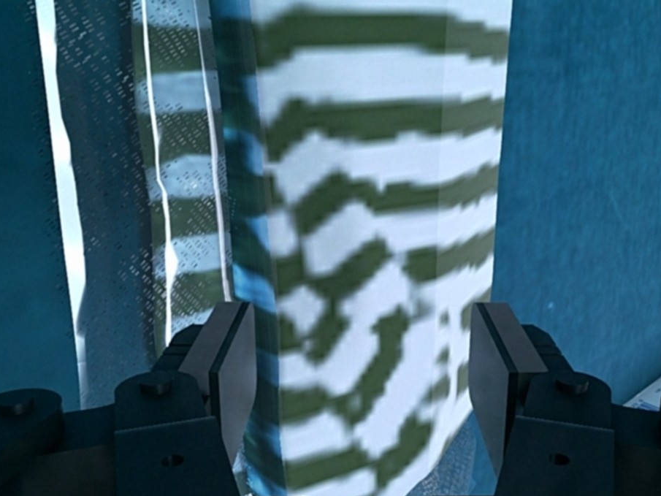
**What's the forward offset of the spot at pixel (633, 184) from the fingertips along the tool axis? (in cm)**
Around 19.2 cm to go.

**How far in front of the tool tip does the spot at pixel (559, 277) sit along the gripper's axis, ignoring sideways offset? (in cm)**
Still 16.0 cm.

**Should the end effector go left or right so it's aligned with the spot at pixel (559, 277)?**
My answer: right.

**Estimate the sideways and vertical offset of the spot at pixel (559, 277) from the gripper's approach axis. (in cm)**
It's 8.4 cm right and 3.6 cm down.

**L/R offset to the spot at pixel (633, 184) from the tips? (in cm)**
Roughly 12.4 cm right.

